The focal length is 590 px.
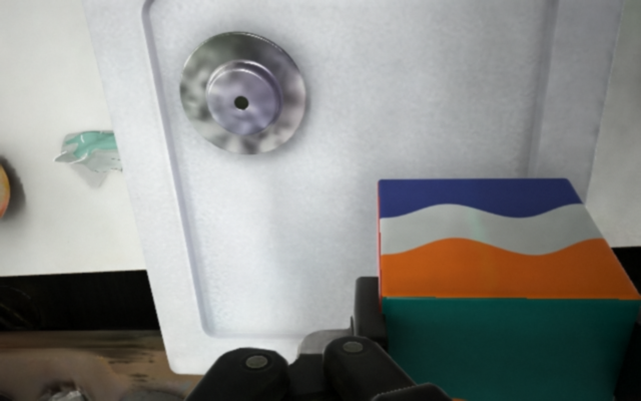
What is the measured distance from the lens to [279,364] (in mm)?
110

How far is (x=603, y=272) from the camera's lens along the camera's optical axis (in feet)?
0.45

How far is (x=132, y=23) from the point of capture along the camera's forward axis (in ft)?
0.67

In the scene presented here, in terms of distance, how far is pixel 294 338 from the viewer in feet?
0.88

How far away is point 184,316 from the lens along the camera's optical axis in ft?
0.88

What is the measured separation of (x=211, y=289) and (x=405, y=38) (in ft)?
0.44

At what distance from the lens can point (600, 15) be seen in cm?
18.9

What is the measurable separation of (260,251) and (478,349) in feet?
0.42

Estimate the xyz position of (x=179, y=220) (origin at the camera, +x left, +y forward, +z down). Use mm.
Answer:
(57, 242, 8)

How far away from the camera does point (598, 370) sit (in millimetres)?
138

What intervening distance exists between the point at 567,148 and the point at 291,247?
0.11 m

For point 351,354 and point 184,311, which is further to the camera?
point 184,311

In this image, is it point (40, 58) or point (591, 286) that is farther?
point (40, 58)

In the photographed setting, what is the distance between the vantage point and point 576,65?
198 millimetres

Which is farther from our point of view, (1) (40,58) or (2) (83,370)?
(2) (83,370)

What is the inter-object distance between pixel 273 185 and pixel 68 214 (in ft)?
0.94

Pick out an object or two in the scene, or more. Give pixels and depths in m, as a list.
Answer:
- silver metal pulley (251, 116): 0.203 m

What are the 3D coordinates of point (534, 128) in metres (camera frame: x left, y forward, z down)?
(-0.076, 0.212, -0.026)
